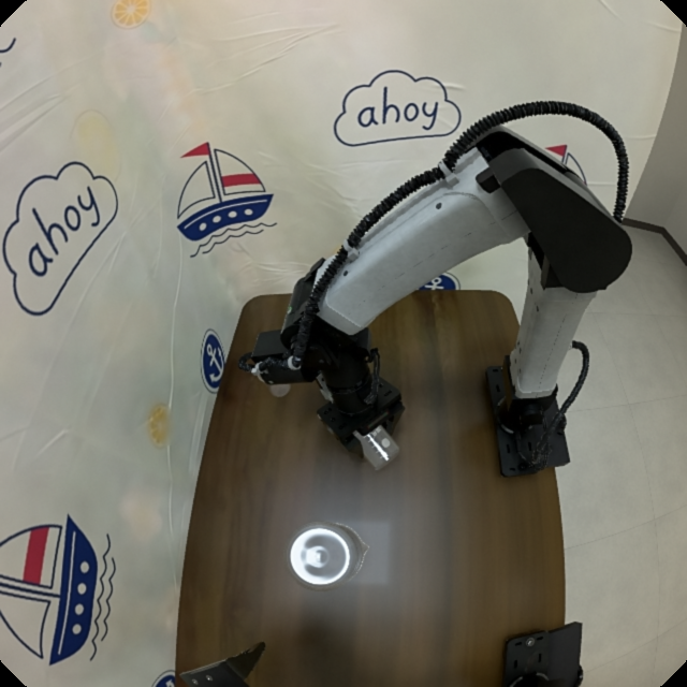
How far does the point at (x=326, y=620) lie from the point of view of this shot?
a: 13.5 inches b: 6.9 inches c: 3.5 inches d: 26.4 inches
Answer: a: 13.5 inches
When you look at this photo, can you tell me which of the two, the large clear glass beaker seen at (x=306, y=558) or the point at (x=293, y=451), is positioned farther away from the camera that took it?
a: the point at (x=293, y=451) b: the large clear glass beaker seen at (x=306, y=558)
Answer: a: the point at (x=293, y=451)
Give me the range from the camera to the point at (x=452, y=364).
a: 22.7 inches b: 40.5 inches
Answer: a: 22.7 inches
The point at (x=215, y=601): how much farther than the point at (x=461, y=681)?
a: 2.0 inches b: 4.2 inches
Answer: b: 4.2 inches
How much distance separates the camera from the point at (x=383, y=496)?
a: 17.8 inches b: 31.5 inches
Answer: a: 17.8 inches
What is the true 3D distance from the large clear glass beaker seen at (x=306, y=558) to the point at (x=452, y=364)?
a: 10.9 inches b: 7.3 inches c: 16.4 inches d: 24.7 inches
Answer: c: 16.4 inches
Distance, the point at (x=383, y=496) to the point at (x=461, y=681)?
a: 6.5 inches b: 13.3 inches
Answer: b: 13.3 inches
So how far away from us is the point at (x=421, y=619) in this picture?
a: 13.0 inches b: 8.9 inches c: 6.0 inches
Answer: a: 13.0 inches
